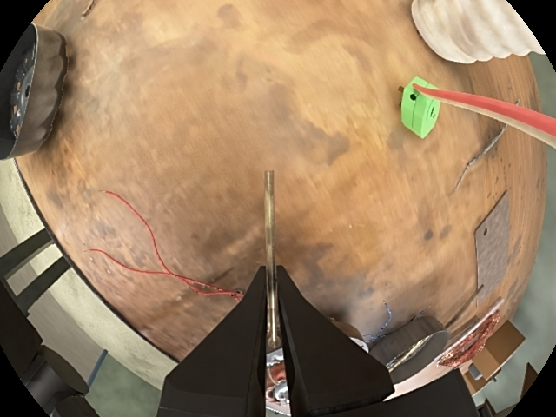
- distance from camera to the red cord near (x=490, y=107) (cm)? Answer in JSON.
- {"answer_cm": 3.4}
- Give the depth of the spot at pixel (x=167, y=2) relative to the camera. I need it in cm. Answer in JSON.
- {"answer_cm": 10.1}
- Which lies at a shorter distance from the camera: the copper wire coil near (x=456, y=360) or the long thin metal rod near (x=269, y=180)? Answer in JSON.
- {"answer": "long thin metal rod"}
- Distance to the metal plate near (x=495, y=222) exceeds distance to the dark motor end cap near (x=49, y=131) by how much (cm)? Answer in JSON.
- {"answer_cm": 8.5}
